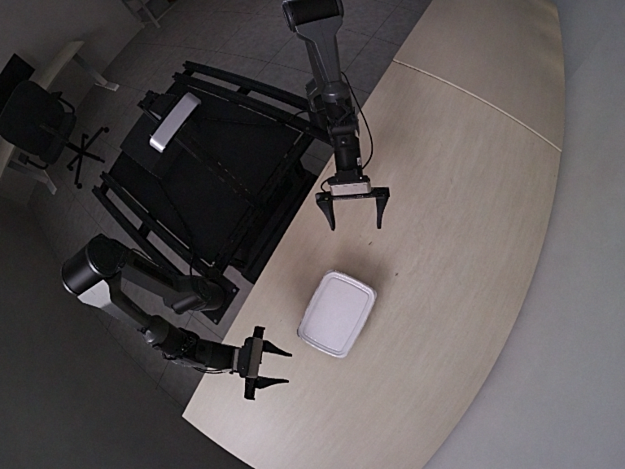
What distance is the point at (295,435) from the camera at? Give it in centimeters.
62.3 cm.
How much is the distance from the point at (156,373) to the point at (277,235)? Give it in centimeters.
127.0 cm.
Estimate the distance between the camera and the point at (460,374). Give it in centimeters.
59.5 cm.
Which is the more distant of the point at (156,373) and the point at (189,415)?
The point at (156,373).
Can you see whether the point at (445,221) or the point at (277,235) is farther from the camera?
The point at (277,235).
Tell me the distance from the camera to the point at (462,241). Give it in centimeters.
66.7 cm.
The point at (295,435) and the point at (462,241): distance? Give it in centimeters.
70.5 cm.
